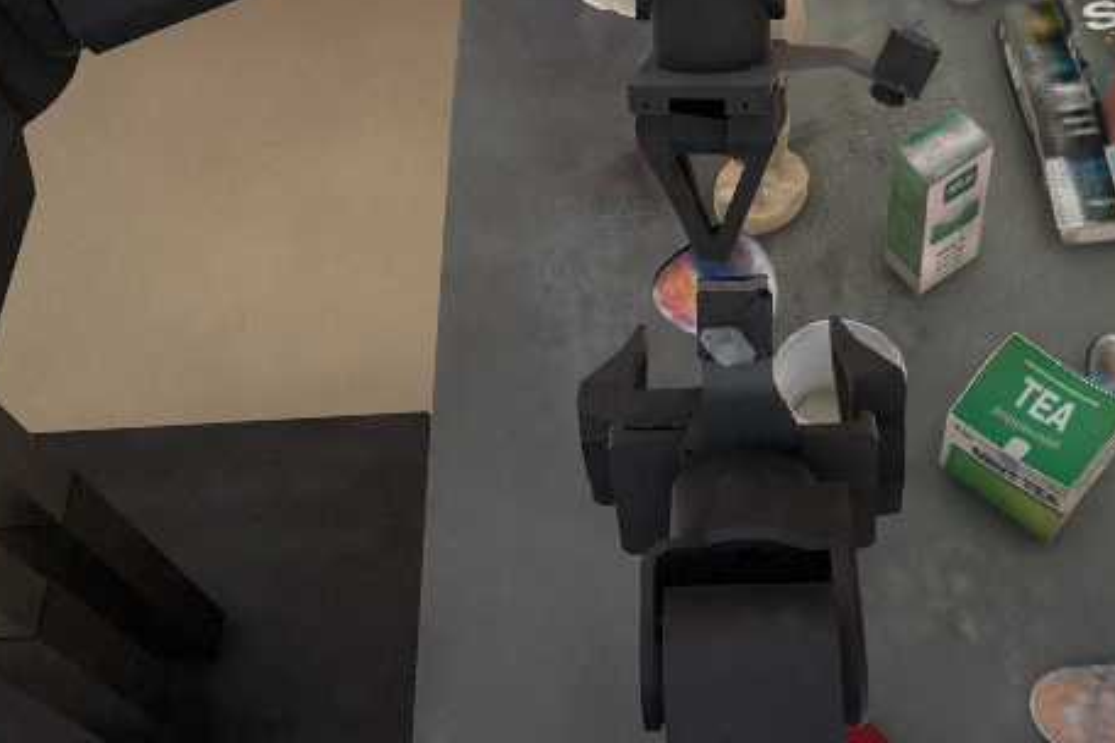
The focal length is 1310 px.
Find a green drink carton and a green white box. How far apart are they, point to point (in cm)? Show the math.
Green drink carton: at (945, 177), depth ≈ 80.1 cm
Green white box: at (1033, 424), depth ≈ 76.3 cm
Gap across the image ≈ 15.3 cm
Depth gap = 80.1 - 76.3 = 3.8 cm
Distance = sqrt(gap across the image^2 + depth gap^2) = sqrt(15.3^2 + 3.8^2) = 15.8 cm
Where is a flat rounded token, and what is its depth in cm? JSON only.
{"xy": [1074, 707], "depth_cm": 74.3}
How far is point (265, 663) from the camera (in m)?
1.36
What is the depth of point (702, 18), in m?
0.59
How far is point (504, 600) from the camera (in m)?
0.82
